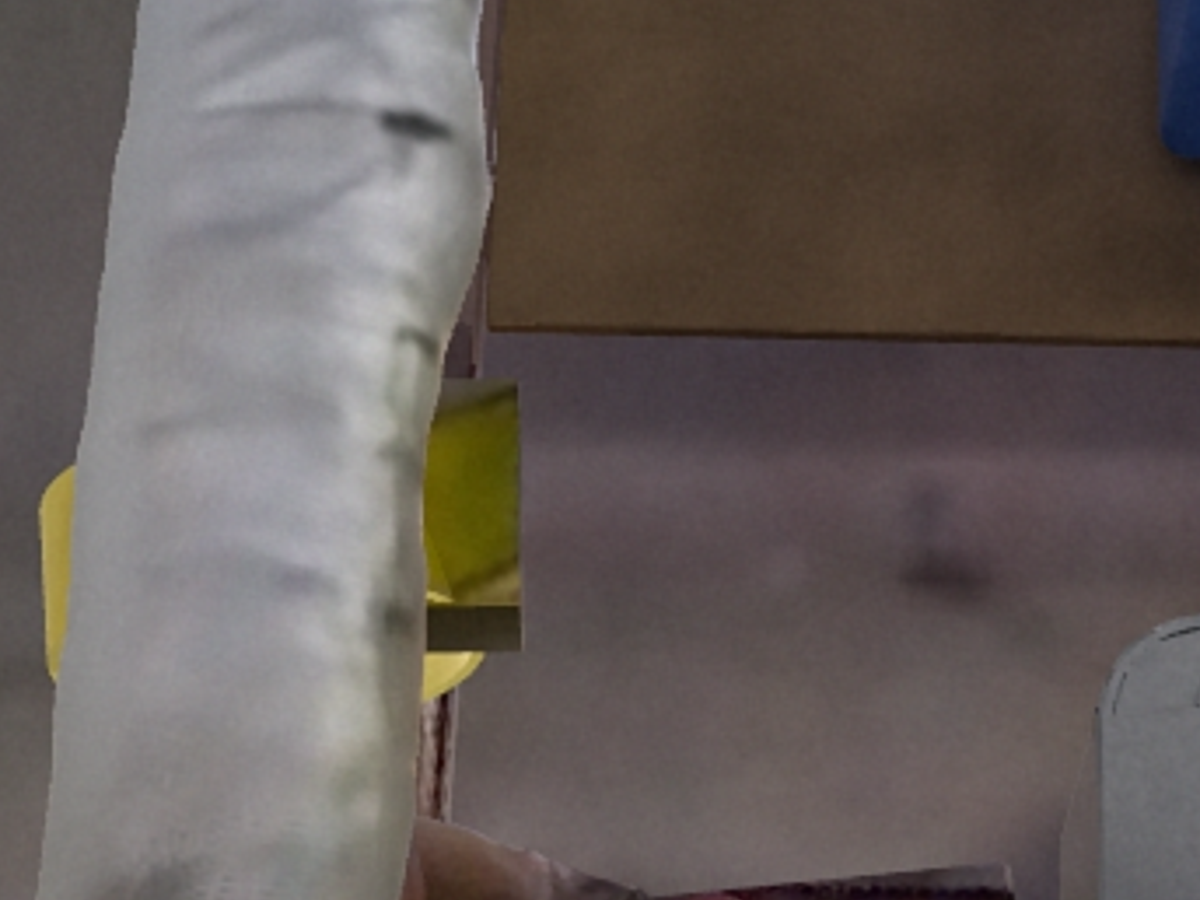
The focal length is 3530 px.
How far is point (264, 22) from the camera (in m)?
0.923
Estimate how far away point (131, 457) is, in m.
0.886
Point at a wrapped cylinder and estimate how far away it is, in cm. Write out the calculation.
Pixel: (299, 618)
Opposite edges: (84, 420), (426, 462)
Apparent span = sqrt((426 - 84)^2 + (462 - 420)^2) = 345 px
True span ≈ 8.8 cm
Distance = focal length * true span / apparent span = 3530 * 8.8 / 345 = 90.0 cm
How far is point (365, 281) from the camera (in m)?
0.901
